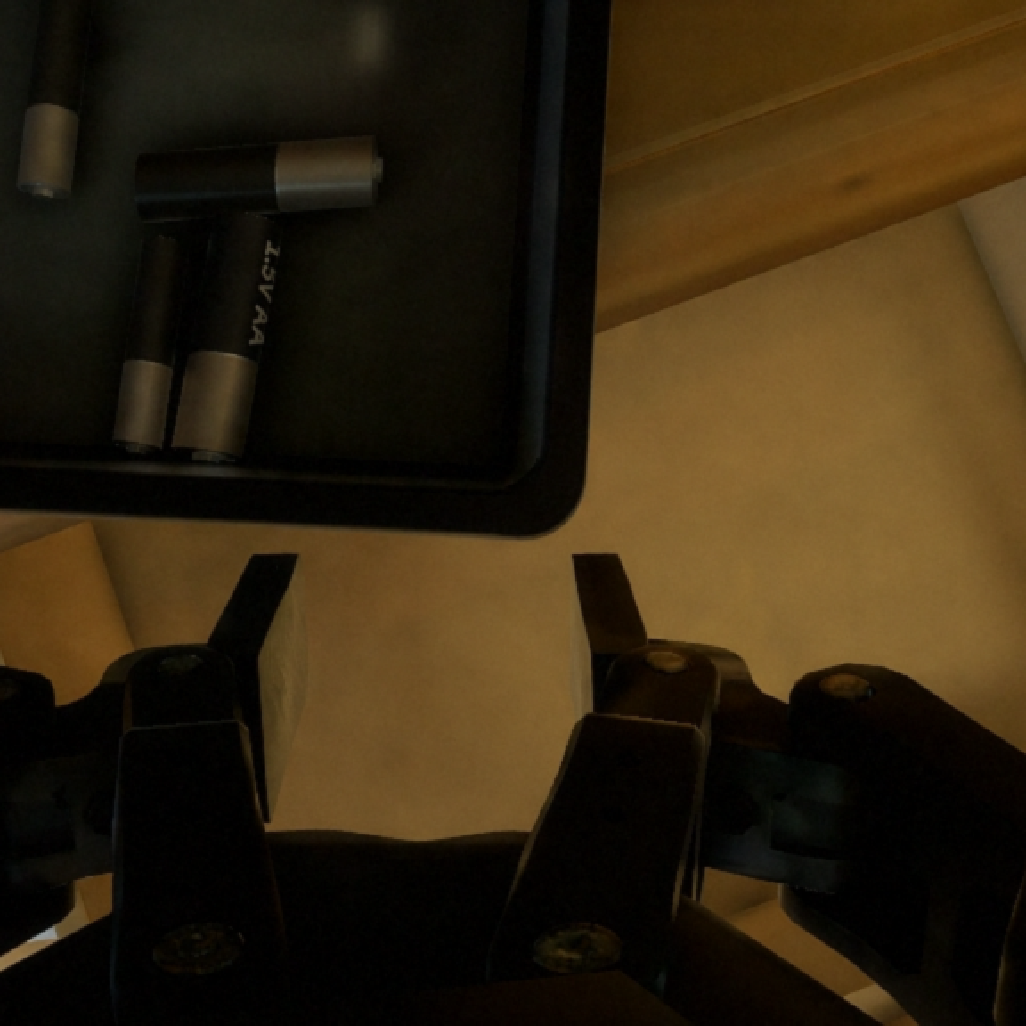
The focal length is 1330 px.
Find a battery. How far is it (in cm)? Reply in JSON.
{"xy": [223, 323], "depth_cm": 26.4}
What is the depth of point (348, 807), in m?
0.433
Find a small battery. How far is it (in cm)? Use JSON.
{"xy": [41, 164], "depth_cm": 27.2}
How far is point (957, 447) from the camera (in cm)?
43.9
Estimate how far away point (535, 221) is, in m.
0.272
